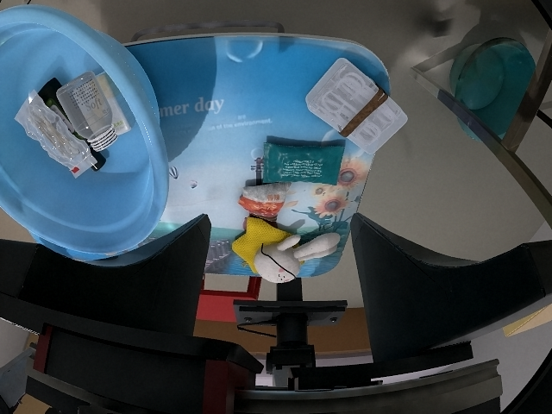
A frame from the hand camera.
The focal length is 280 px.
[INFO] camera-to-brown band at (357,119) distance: 0.234 m
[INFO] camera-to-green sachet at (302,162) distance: 0.281 m
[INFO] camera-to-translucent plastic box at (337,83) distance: 0.213 m
